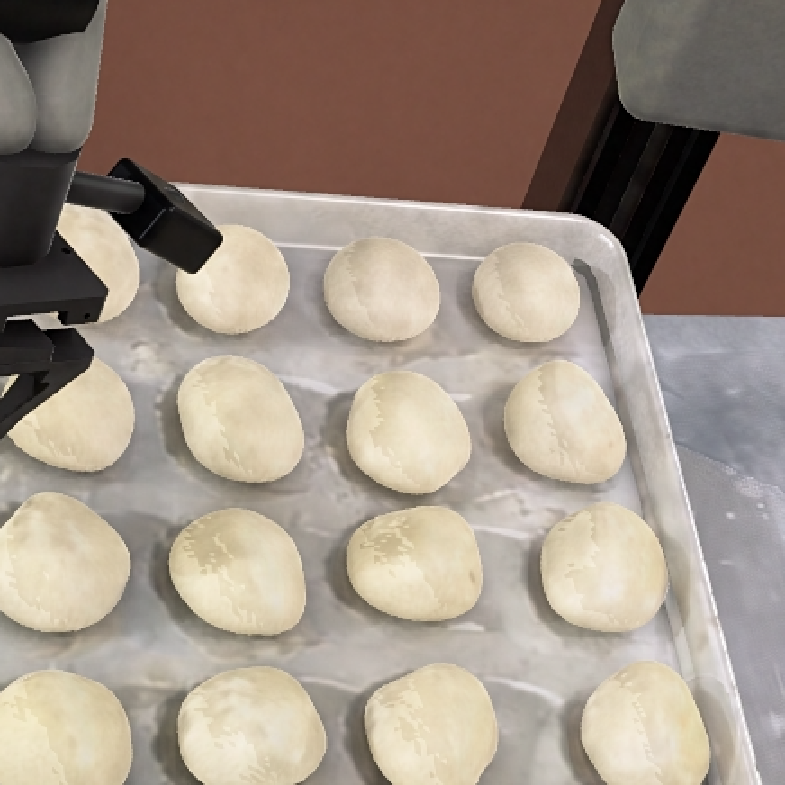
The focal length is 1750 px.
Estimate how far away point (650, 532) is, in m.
0.888
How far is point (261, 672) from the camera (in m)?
0.795
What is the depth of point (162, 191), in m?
0.734
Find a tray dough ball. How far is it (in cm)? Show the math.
Location: (360, 276)
Edges: (324, 289), (439, 289)
Span in pixels = 439 - 324 = 115 px
Real span ≈ 6.3 cm
Distance = focal length * real span / span in pixels = 1750 * 6.3 / 115 = 95.9 cm
